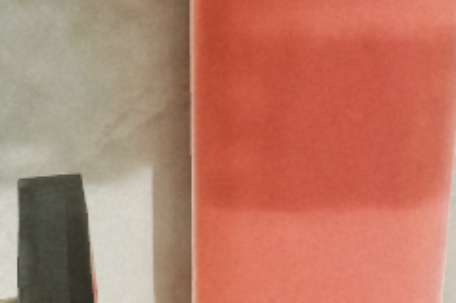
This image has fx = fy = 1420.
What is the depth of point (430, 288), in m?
0.223
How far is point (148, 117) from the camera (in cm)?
21.8
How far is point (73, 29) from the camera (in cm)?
20.6
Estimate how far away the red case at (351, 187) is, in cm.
20.8
